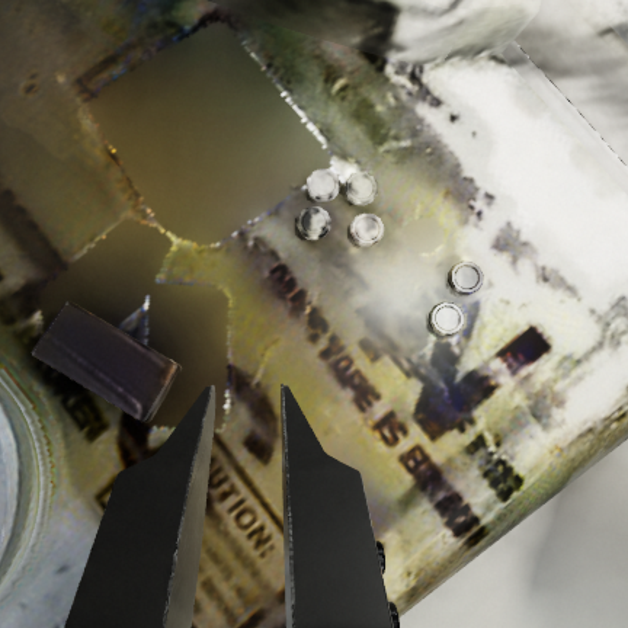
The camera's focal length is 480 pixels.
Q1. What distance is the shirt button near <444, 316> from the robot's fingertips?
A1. About 6.6 cm.

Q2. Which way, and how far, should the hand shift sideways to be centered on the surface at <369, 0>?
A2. Right by 3.4 cm.

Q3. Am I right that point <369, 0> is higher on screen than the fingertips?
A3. Yes.

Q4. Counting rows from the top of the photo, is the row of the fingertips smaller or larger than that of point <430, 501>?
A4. Smaller.

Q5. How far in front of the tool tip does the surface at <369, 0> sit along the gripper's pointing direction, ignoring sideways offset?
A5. About 7.8 cm.

